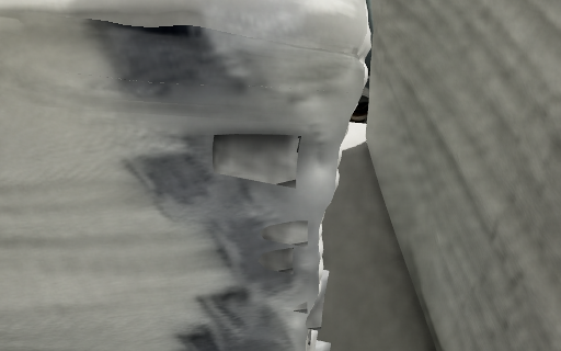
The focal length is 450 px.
i need the depth for the spot at pixel [156, 162]
Options: 11.2 in | 6.2 in
Answer:
6.2 in
I'm checking: the spot at pixel [379, 256] further than 30 in from the camera?
Options: No | Yes
Answer:
No
Find out if the spot at pixel [178, 65] is farther than 10 in from the camera
Options: Yes | No
Answer:
No
Give the depth of the spot at pixel [124, 321] relative to the camera.
Options: 5.9 in | 8.4 in | 11.9 in | 16.9 in
Answer:
8.4 in
What distance separates the spot at pixel [249, 76] from the camera?
Options: 2.4 in | 4.9 in | 10.1 in | 20.9 in
Answer:
4.9 in
Guess how far the spot at pixel [396, 216] is from the lens.
Options: 15.5 in | 74.2 in | 162.5 in | 33.9 in
Answer:
15.5 in
Depth estimate for the spot at pixel [125, 188], please.
Options: 13.7 in | 28.5 in | 3.1 in | 6.6 in
Answer:
6.6 in
